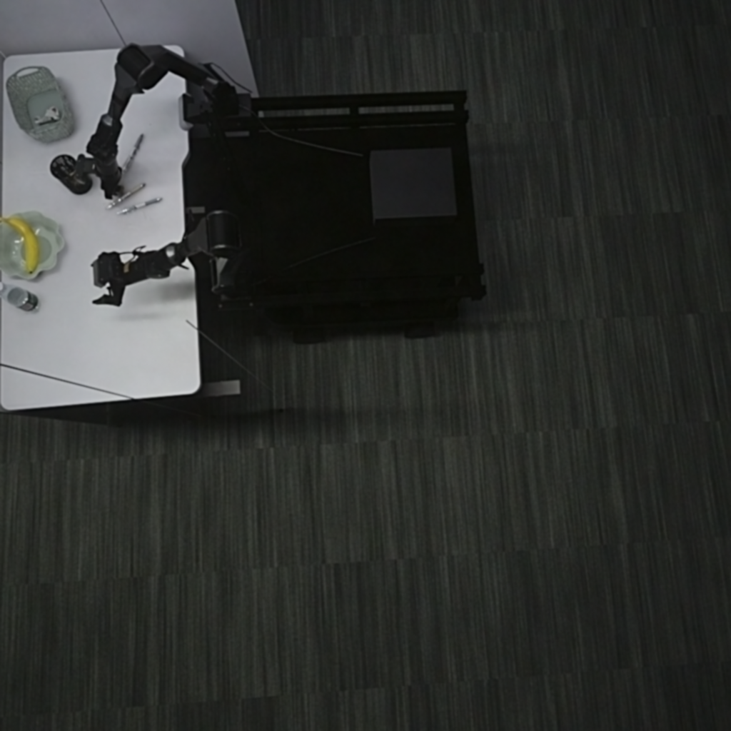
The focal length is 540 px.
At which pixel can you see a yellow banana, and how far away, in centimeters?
[31,260], 166.3 centimeters

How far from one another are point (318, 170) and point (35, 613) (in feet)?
6.882

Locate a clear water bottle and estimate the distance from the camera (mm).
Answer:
(35,305), 1650 mm

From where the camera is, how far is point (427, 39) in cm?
271.7

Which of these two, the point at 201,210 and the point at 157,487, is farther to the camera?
the point at 157,487

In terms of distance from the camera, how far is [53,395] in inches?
64.75

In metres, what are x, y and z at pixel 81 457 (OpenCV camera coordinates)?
(-1.221, 0.398, 2.342)

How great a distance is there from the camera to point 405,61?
2.693m

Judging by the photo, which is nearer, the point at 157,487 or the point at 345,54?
the point at 157,487

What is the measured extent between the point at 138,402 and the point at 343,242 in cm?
122.8

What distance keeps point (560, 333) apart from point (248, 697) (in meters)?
2.049

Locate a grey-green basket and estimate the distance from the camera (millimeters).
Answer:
(34,102), 1792 millimeters

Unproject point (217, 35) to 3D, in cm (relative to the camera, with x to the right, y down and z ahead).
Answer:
(-50.1, -111.6, 184.0)

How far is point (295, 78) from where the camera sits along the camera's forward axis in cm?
266.1

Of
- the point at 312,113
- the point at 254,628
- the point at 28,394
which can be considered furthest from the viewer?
the point at 312,113

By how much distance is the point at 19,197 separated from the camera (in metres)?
1.742

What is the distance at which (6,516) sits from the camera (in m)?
2.294

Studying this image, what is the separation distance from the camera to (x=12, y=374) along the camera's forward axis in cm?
165.1

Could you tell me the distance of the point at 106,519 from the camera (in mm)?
2304

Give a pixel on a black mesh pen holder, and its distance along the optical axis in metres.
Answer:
(60, 177), 1.708 metres

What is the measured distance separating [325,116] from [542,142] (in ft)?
4.363
